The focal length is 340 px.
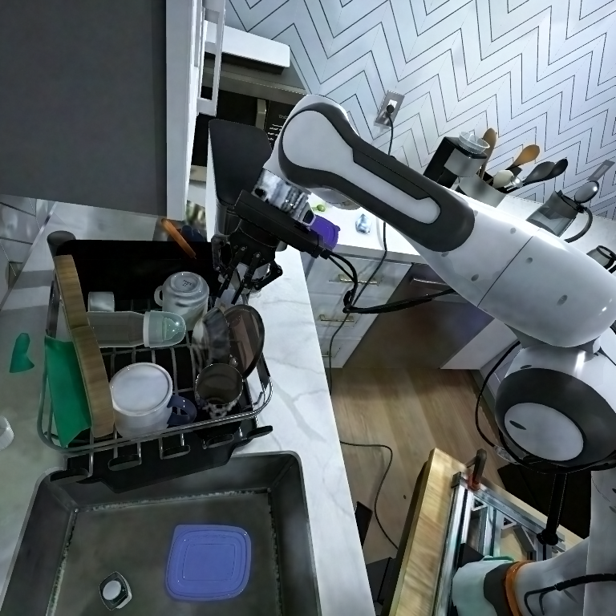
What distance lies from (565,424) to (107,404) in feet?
1.576

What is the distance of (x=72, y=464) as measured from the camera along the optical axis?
1.701 ft

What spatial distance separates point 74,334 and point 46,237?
0.521m

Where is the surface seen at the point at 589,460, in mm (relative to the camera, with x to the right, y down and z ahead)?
(272, 148, 331)

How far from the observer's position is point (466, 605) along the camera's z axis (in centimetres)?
64.9

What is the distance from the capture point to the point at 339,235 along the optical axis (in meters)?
1.146

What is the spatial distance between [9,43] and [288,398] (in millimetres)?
615

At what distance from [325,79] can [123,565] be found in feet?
5.139

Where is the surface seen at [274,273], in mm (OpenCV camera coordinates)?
(-58, -60, 599)

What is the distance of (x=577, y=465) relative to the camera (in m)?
0.342

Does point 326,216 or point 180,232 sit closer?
point 180,232

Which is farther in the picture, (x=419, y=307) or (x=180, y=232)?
(x=419, y=307)

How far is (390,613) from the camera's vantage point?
0.691 m

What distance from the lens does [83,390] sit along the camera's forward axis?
1.343 ft

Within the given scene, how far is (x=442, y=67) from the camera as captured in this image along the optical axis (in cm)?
134.1

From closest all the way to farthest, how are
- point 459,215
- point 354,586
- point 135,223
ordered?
point 459,215 → point 354,586 → point 135,223

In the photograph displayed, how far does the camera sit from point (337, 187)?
39.4 cm
